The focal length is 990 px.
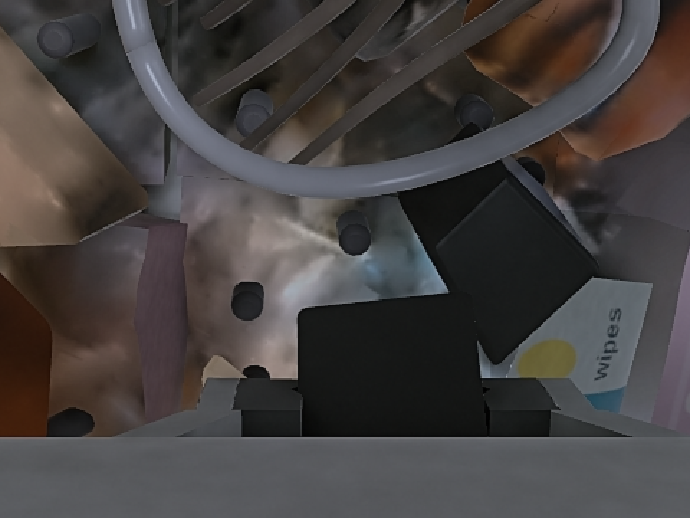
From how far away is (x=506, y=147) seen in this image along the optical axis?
0.161 metres

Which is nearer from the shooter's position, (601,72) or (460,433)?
(460,433)

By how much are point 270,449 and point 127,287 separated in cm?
10.2

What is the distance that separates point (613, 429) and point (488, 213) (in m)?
0.070

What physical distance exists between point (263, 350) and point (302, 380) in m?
0.082

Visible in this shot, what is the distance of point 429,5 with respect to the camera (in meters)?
0.162

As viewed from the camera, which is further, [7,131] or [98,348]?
[98,348]

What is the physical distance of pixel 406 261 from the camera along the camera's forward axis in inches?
8.56

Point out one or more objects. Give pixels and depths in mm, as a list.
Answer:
- light grey ring (538,125): 162 mm

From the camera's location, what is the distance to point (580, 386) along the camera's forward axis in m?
0.203

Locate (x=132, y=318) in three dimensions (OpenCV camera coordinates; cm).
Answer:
(-4.1, 1.2, 19.0)

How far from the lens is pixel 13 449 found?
0.305 ft

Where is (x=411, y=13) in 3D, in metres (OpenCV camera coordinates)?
(0.011, -0.040, 0.162)

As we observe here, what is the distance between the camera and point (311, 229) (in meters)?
0.214

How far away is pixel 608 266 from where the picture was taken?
22.1 cm

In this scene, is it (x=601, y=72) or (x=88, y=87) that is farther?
(x=88, y=87)

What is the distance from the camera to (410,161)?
0.160 meters

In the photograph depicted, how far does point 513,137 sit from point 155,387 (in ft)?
0.305
